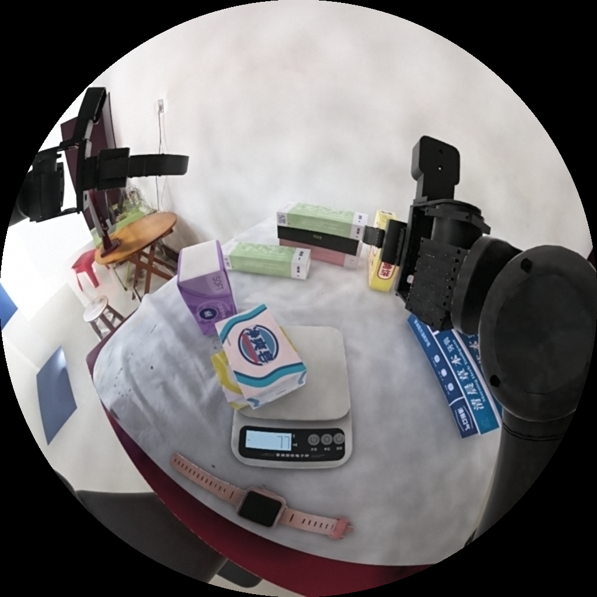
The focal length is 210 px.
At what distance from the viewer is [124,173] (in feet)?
0.469

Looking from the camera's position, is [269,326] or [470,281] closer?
[470,281]

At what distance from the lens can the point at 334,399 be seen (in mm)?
219

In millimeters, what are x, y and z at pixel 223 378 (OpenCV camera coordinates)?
(-82, 86, 201)

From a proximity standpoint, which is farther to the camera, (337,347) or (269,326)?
(337,347)

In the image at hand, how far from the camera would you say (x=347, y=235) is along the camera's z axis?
1.276ft

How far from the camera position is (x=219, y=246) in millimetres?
283

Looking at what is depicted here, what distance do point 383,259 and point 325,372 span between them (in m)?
0.155

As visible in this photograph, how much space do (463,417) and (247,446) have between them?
0.290 meters

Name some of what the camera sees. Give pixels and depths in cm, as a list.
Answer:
- green box (283, 264): 39.4 cm
- pink smartwatch (265, 506): 13.8 cm
- purple tissue box (214, 294): 25.7 cm
- black box (351, 249): 40.5 cm
- monitor (101, 221): 70.5 cm
- toothpaste box (446, 381): 23.4 cm

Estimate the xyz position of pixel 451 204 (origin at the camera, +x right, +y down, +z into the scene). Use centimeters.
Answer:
(10.7, -6.6, 10.6)

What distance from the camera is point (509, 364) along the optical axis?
0.163 feet

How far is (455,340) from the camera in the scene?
0.218m

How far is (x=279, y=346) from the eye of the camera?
19.0cm

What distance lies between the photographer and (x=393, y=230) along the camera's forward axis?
0.212 meters

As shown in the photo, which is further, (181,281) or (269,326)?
(181,281)

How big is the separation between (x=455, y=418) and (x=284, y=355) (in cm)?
27.6

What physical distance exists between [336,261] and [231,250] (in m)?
0.229
